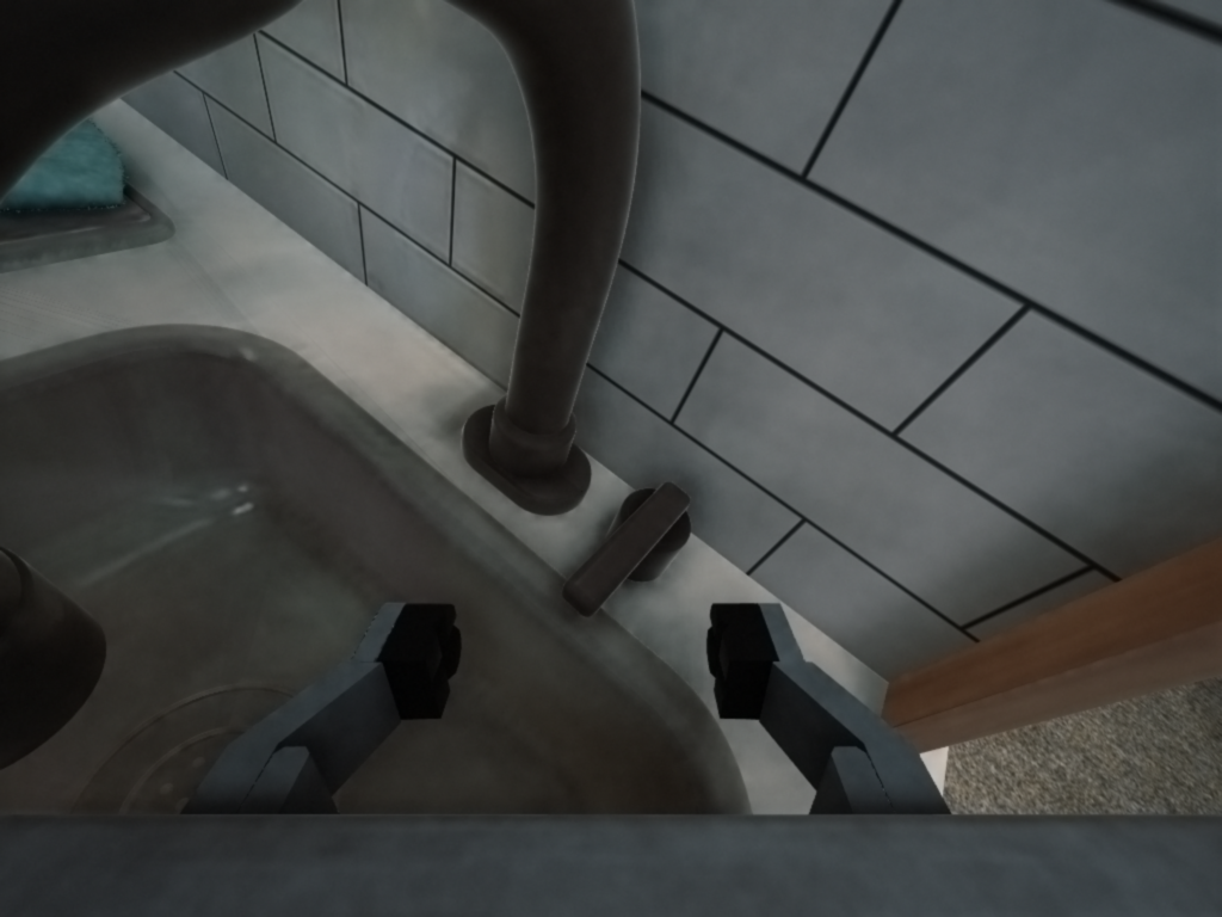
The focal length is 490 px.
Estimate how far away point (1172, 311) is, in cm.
7.9
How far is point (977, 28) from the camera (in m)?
0.075
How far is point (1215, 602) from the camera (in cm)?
8.3
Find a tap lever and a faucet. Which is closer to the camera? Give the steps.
Tap lever: pixel (631, 536), depth ≈ 12.7 cm
Faucet: pixel (591, 201), depth ≈ 9.1 cm
Comparison: 9.1 < 12.7
Answer: faucet
